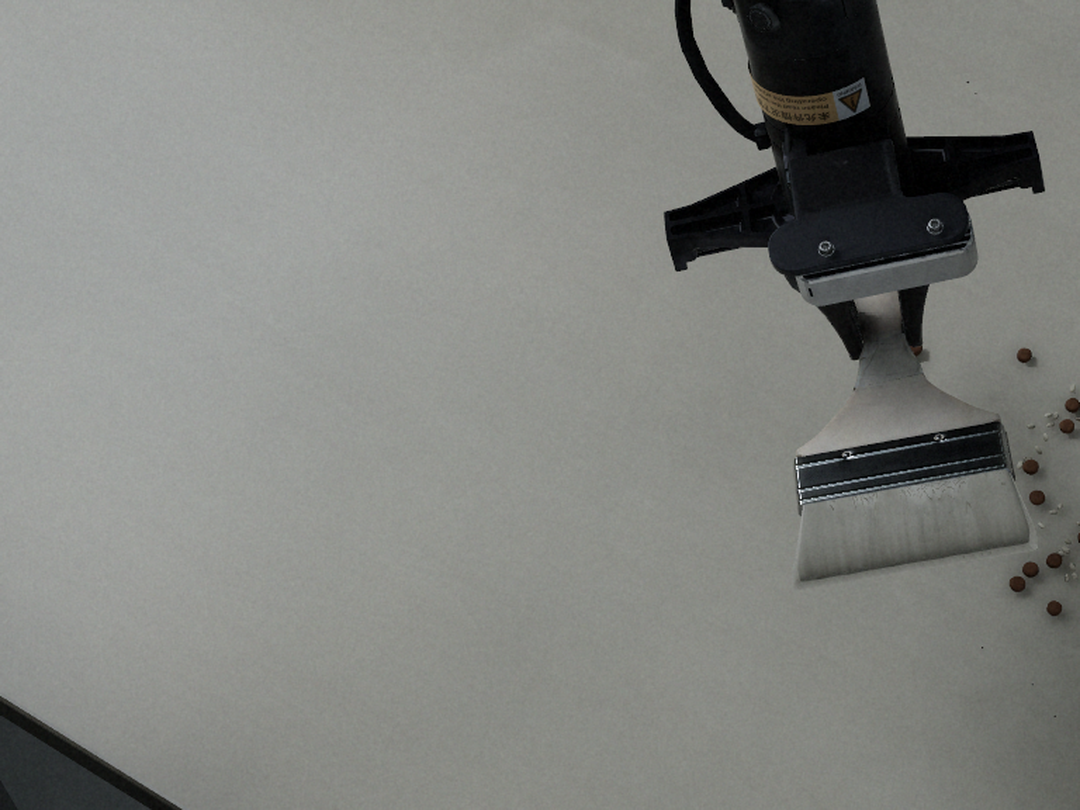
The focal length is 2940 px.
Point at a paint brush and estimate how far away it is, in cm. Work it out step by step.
Location: (918, 508)
Opposite edges: (797, 449), (999, 414)
Apparent size = sqrt((999 - 797)^2 + (449 - 414)^2) = 205 px
Actual size ≈ 8.9 cm
Distance from the camera = focal length * actual size / apparent size = 2940 * 8.9 / 205 = 127.6 cm
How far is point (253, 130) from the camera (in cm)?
155.1
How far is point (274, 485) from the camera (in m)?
1.442
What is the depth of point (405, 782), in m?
1.358
